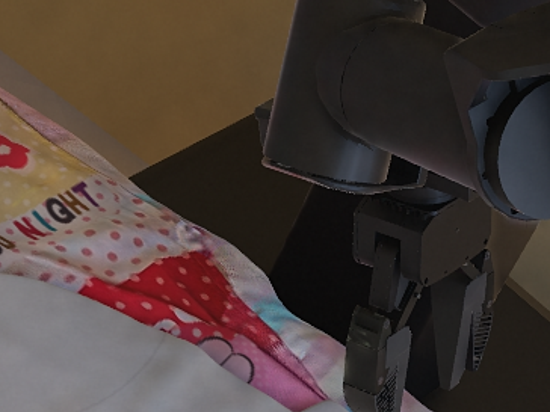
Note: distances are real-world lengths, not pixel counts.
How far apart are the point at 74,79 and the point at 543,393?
730mm

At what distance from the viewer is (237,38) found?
2.421 m

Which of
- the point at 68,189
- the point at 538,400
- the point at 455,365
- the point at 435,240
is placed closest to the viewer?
the point at 435,240

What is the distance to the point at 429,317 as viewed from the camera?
190.3 cm

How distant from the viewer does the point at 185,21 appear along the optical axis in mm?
2453

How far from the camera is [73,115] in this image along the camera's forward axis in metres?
2.593

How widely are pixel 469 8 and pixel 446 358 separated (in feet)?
0.786

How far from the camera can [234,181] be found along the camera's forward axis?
2.206 m

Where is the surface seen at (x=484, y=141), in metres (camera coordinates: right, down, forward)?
(0.107, -0.033, 1.160)

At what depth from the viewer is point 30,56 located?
8.555 ft

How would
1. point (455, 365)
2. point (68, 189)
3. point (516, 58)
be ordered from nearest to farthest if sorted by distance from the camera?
point (516, 58) → point (455, 365) → point (68, 189)

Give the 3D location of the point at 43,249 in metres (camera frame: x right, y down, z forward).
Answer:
(-0.164, 0.031, 1.609)

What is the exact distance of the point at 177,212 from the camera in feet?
7.047

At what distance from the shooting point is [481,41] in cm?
113.2

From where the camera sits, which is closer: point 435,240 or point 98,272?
point 435,240

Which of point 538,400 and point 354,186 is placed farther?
point 538,400

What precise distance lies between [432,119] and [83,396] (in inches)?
16.21

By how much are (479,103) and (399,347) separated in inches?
13.31

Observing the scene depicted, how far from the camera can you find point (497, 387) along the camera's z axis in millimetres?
2124

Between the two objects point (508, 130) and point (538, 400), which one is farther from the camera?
point (538, 400)

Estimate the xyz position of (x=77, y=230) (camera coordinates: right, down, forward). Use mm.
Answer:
(-141, 17, 1634)

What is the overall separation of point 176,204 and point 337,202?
11.47 inches

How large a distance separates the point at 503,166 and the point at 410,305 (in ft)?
1.026
